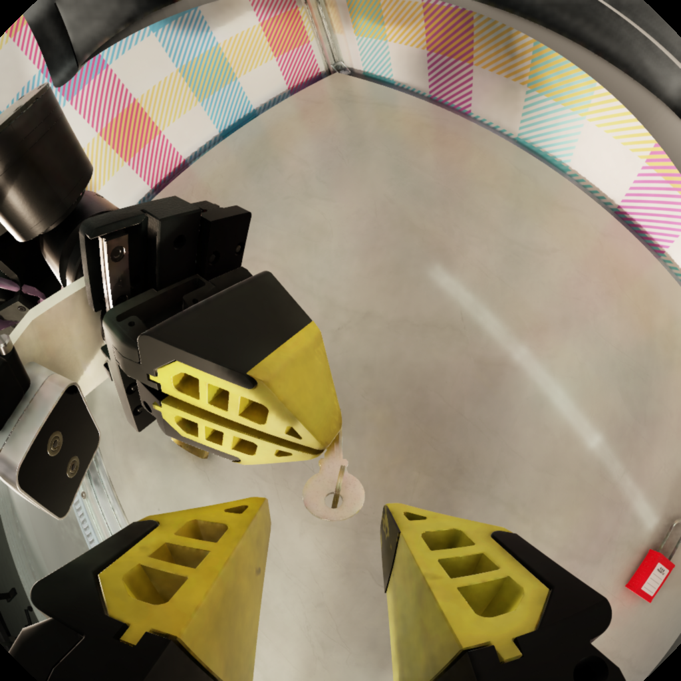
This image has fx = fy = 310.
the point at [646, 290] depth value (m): 0.227
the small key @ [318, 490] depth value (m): 0.092
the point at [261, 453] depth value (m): 0.108
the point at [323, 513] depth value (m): 0.087
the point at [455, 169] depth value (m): 0.327
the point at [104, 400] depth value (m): 0.348
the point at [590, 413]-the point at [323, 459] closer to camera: point at [323, 459]
